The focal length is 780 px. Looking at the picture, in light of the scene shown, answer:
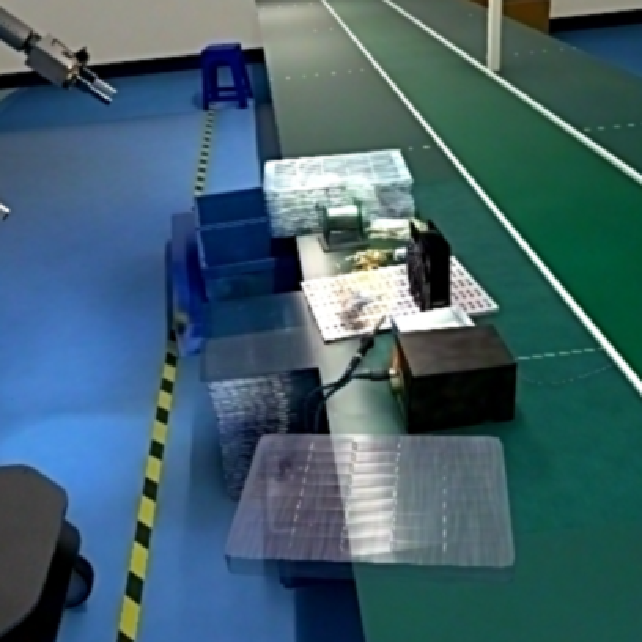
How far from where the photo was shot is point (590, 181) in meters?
1.973

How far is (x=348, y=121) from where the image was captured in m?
2.647

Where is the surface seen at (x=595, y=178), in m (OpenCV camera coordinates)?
(0.702, -0.363, 1.990)

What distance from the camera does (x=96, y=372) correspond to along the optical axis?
9.412 feet

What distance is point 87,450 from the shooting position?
244.9 centimetres

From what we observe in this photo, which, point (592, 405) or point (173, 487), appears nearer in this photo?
point (592, 405)

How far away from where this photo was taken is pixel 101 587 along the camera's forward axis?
6.363ft

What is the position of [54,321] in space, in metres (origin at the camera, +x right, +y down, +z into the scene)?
(-1.119, 0.004, 3.257)

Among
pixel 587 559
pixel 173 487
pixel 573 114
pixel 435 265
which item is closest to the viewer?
pixel 587 559

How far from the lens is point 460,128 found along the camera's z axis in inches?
98.10

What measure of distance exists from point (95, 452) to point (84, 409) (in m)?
0.263

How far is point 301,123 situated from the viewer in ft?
8.791

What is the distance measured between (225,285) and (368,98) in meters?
0.880

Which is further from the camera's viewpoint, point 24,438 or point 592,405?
point 24,438

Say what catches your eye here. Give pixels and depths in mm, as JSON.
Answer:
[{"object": "black soldering station", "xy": [457, 384], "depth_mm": 1079}, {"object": "black fume fan", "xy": [424, 261], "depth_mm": 1387}, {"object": "work board", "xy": [331, 324], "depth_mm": 1399}]

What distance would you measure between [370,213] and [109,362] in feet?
4.984

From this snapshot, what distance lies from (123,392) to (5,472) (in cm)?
95.7

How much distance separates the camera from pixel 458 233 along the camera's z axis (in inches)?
68.38
